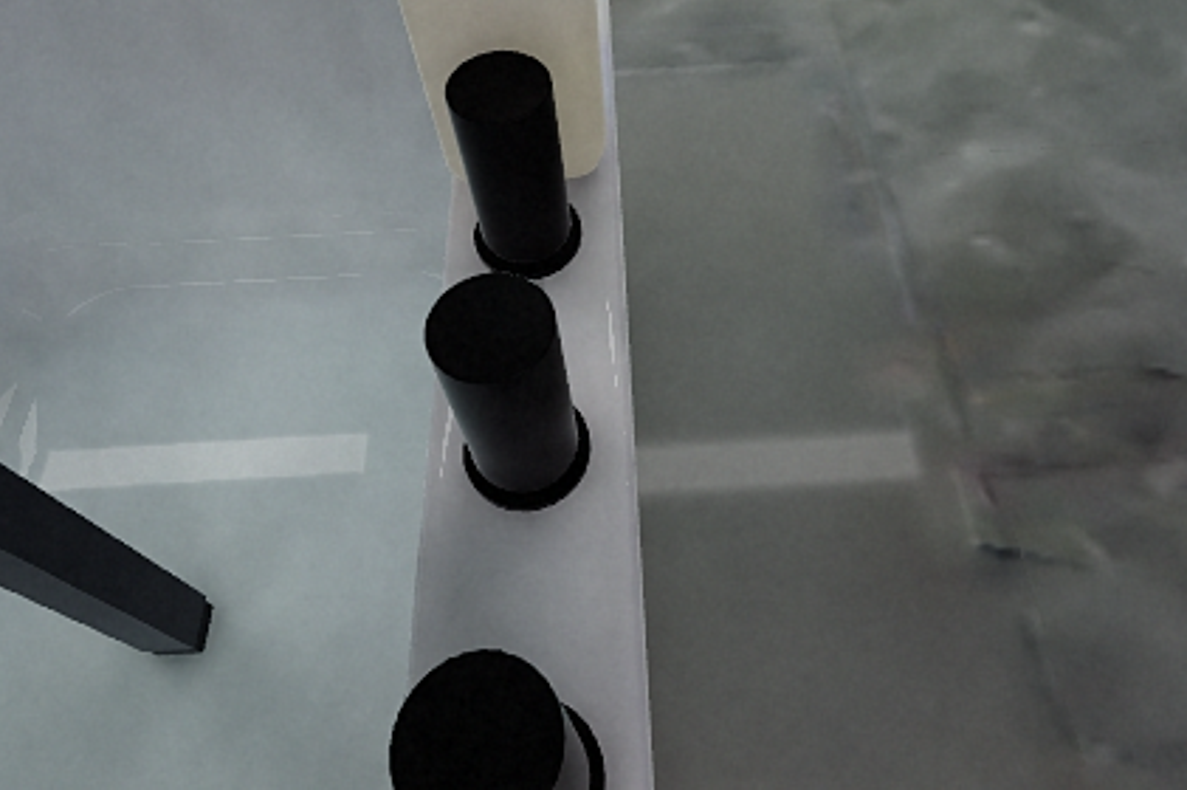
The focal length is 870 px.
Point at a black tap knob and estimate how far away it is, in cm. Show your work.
Pixel: (506, 100)
Edge pixels: (465, 175), (560, 156)
Size in pixels = sqrt((560 - 465)^2 + (175 - 156)^2) = 97 px
True size: about 3.5 cm
Distance = focal length * true size / size in pixels = 870 * 3.5 / 97 = 31.4 cm
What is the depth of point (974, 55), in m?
1.269
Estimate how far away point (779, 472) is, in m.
0.907
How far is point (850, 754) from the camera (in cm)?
75.6
